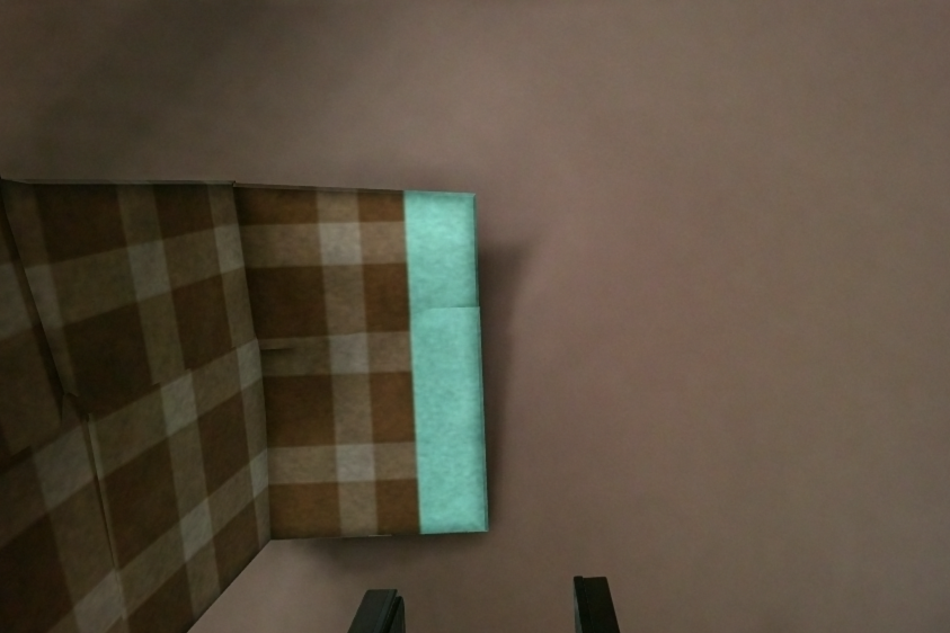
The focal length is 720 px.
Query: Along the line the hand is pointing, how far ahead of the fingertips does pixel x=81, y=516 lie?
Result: 19 mm
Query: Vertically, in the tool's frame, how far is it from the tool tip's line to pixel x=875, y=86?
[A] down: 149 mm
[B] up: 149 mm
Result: [B]
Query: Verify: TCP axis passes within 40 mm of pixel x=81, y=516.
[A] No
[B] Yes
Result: [A]
